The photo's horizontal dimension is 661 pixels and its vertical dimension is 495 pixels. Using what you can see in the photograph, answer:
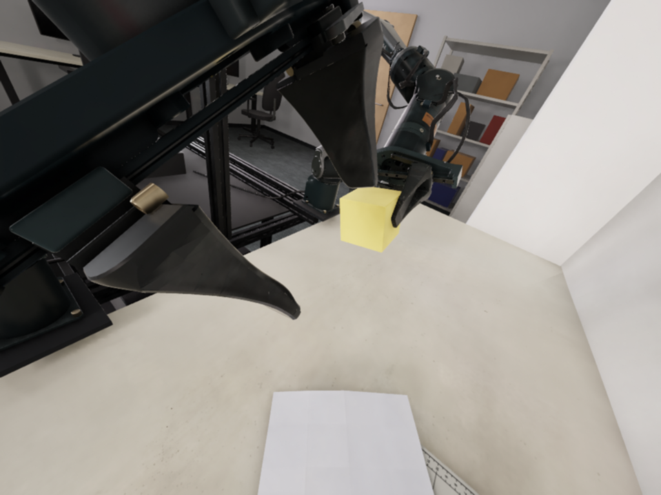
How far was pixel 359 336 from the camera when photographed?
0.40m

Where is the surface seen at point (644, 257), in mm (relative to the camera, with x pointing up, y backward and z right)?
(-24, -549, 759)

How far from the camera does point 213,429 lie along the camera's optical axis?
25.7 cm

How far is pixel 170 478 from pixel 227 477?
0.05 metres

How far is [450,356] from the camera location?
408mm

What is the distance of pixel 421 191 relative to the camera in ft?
0.97

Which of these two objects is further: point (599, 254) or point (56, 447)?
point (599, 254)

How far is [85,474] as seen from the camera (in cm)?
21.2

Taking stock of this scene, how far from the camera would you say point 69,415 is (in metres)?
0.24

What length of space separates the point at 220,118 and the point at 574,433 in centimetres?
58.5

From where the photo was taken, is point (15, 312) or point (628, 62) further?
point (628, 62)

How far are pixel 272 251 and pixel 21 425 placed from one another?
0.39 metres

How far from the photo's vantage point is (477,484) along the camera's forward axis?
10.63 inches

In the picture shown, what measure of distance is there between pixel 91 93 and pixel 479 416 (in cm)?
48.0

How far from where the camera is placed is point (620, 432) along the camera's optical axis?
36.2 cm

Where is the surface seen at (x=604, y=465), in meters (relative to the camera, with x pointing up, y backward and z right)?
(-0.305, -0.318, 0.384)

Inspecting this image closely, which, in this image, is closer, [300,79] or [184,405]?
[300,79]
